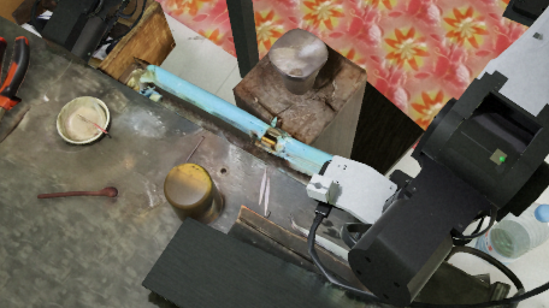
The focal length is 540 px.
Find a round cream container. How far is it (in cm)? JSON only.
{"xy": [71, 130], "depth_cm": 72.7}
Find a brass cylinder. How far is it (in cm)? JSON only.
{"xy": [198, 190], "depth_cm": 60.9}
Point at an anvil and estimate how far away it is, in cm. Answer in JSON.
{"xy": [303, 55], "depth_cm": 73.8}
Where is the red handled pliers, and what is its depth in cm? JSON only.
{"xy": [10, 82], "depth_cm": 74.4}
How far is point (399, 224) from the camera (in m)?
0.382
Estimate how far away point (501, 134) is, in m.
0.364
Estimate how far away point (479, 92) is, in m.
0.367
